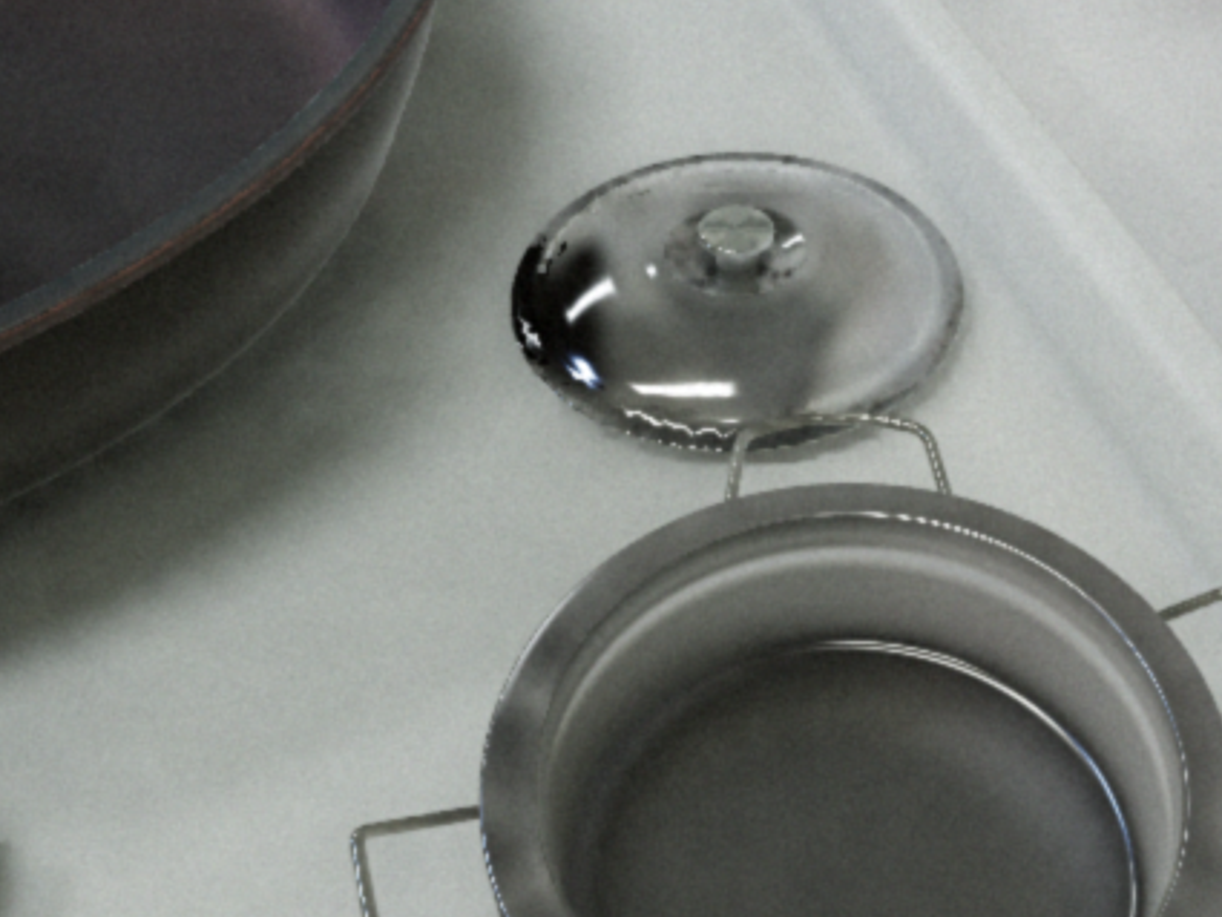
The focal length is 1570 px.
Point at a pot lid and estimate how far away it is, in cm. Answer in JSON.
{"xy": [708, 340], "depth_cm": 30.1}
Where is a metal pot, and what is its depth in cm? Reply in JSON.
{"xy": [973, 731], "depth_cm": 24.2}
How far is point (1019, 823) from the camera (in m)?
0.23
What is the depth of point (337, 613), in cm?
27.3
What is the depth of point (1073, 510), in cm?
28.9
